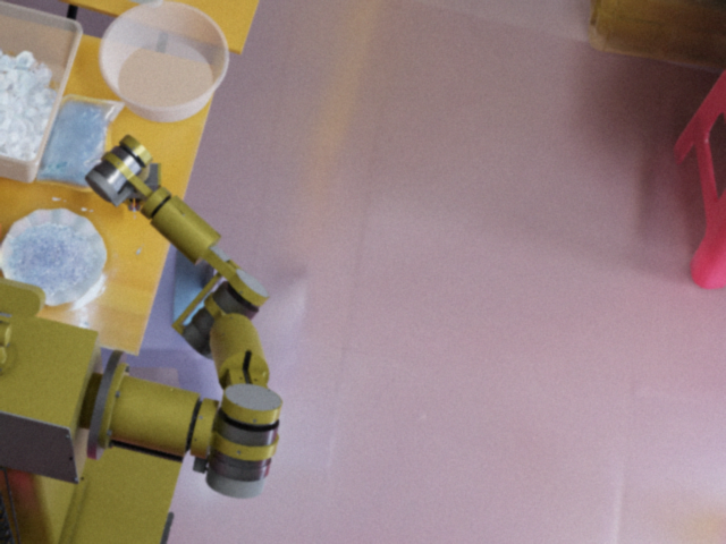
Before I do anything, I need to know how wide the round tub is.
about 0.8 ft
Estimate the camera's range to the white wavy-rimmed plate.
about 14.8 ft
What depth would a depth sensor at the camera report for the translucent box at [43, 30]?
about 14.9 ft
